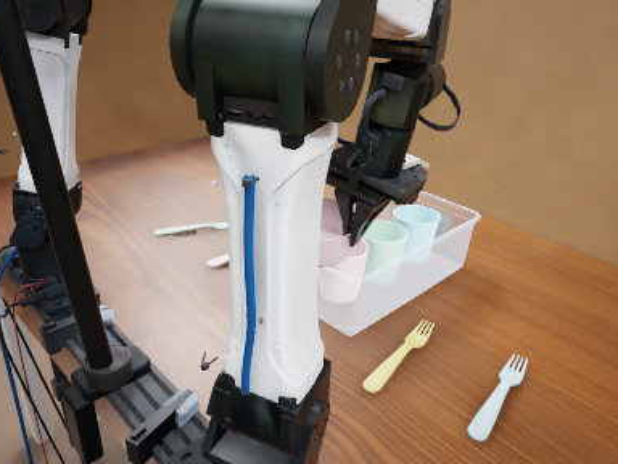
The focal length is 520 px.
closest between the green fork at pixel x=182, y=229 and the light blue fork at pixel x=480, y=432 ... The light blue fork
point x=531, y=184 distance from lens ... 981 millimeters
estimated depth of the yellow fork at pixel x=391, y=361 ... 648 millimeters
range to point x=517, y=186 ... 1003 millimeters
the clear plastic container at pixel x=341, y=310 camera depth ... 690 millimeters
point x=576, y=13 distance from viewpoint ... 844 millimeters
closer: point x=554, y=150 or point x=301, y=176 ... Point x=301, y=176
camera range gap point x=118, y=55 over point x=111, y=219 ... 253 millimeters
